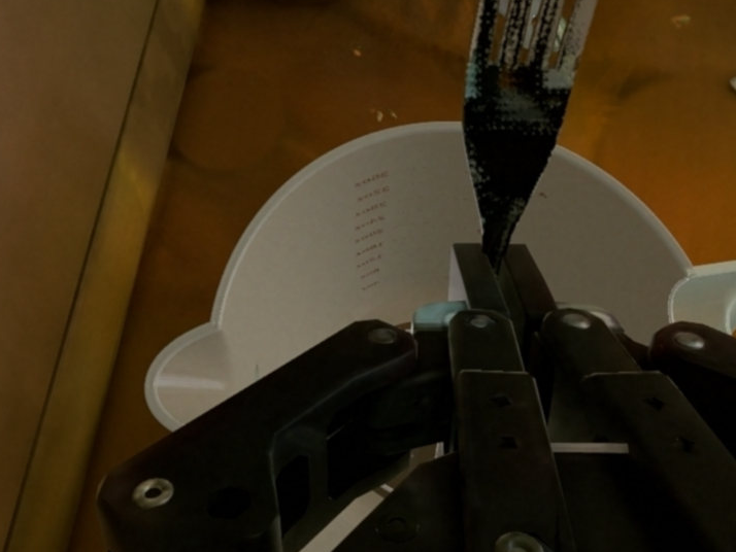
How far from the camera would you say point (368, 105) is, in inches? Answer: approx. 13.1 in
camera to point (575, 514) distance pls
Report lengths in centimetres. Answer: approx. 8.8 cm
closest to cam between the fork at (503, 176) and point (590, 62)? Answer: the fork at (503, 176)
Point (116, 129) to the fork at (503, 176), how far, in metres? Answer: approx. 0.180 m
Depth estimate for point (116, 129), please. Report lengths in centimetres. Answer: approx. 27.3 cm
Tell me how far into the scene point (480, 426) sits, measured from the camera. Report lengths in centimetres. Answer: approx. 9.3 cm
